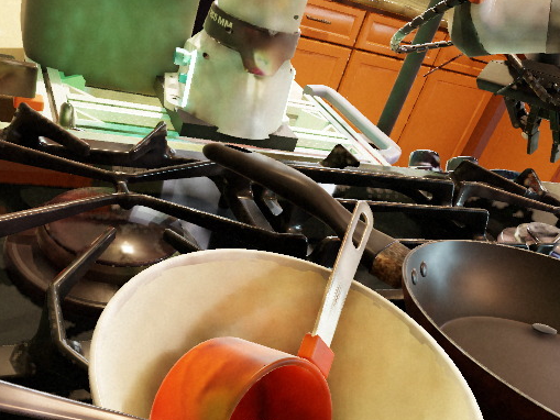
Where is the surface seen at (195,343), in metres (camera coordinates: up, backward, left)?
(-0.048, -0.201, 0.031)

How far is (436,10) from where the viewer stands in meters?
0.62

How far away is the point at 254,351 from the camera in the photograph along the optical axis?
17.4cm

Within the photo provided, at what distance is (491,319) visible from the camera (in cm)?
34.9

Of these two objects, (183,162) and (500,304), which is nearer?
(500,304)

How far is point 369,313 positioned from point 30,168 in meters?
0.33

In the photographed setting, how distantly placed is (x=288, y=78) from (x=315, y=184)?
1.507 ft

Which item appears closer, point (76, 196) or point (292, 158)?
point (76, 196)

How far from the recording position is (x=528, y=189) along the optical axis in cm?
67.6

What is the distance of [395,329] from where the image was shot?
196 millimetres

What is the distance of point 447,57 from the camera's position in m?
2.63

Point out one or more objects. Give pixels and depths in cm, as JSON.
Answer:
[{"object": "red measuring cup", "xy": [201, 401], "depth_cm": 15.9}, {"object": "grate", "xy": [55, 361], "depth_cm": 22.6}]

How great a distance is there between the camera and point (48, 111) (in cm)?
66.8

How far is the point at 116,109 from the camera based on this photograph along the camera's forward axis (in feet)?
2.41

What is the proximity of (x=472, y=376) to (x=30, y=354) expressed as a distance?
0.19m

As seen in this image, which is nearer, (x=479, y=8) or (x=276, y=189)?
(x=276, y=189)

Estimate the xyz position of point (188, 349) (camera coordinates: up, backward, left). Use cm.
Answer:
(-5.0, -20.0, 3.3)

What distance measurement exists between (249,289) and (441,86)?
8.843ft
